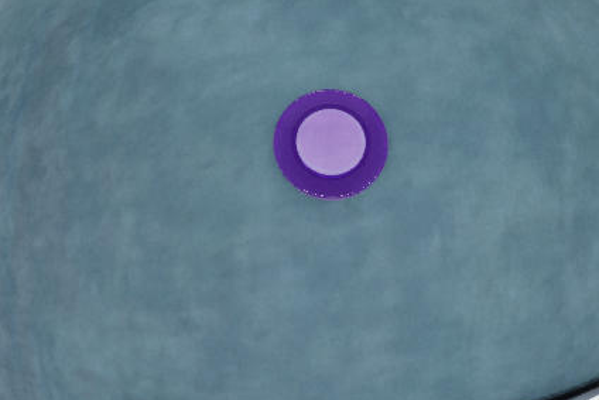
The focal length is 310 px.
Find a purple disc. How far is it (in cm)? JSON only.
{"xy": [348, 140], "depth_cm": 7.5}
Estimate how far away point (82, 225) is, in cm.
9.7
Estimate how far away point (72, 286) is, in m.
0.097
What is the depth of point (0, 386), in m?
0.109
